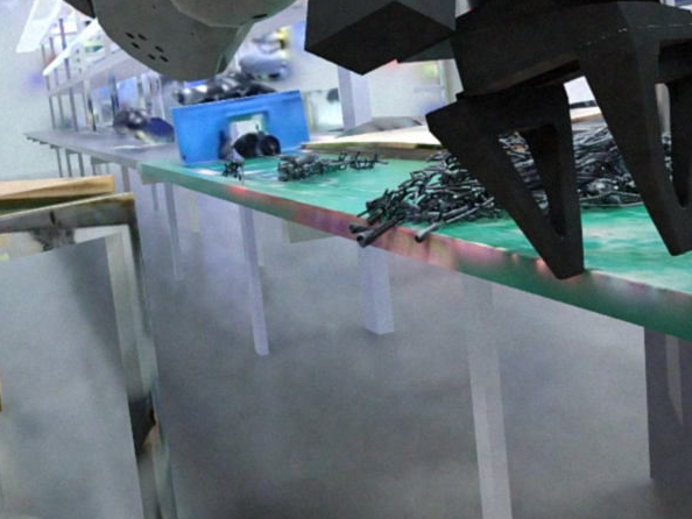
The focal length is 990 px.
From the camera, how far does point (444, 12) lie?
11.33 inches

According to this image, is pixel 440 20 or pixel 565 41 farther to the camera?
pixel 565 41

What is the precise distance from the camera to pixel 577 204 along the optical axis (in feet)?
1.261

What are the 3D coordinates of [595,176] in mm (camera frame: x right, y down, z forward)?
(269, -90, 1067)

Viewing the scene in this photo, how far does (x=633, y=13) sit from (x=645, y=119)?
0.111 ft

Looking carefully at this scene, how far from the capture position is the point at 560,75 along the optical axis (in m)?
0.377

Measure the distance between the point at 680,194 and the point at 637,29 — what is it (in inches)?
2.59

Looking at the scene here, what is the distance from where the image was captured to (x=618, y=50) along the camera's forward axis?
0.308m

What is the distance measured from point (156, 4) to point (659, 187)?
43.0cm

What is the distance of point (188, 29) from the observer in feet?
2.210

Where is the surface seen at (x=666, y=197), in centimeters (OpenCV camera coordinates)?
(10.7, -2.1, 33.1)

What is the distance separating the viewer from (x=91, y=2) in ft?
2.527

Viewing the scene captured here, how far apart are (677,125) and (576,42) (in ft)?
0.187

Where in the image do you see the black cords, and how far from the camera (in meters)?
(299,162), 1.759 meters

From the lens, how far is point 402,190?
114.7cm

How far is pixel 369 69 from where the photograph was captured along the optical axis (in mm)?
316
